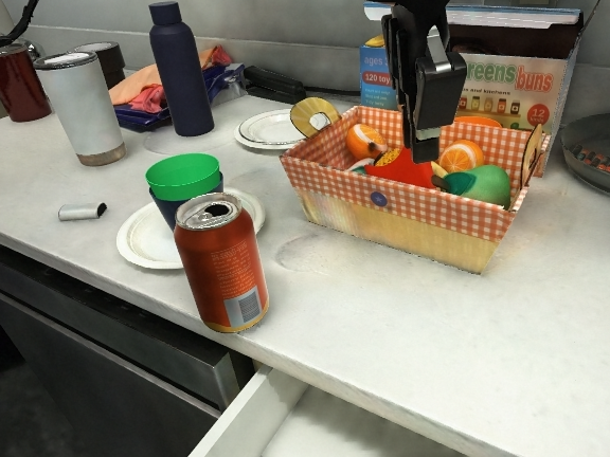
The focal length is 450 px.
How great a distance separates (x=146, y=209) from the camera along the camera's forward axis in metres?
0.602

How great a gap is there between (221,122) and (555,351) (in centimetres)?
71.5

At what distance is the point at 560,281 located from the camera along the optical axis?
16.93 inches

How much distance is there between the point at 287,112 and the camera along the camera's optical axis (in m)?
0.850

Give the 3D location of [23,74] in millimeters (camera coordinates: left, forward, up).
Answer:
(562, 946, 310)

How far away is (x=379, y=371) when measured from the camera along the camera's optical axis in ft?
1.211

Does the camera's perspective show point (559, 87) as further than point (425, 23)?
Yes

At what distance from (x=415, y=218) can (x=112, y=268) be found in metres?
0.345

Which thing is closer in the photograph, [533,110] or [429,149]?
[429,149]

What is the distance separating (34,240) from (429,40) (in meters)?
0.544

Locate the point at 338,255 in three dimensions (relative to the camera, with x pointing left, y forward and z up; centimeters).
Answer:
(-3.8, 50.4, -3.1)

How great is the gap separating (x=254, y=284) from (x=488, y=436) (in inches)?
8.72

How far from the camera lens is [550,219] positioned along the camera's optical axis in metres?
0.517

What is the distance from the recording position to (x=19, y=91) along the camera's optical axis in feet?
3.124

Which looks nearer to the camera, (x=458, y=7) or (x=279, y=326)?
(x=279, y=326)

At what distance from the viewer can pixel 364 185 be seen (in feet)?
1.497

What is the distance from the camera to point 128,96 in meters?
0.977
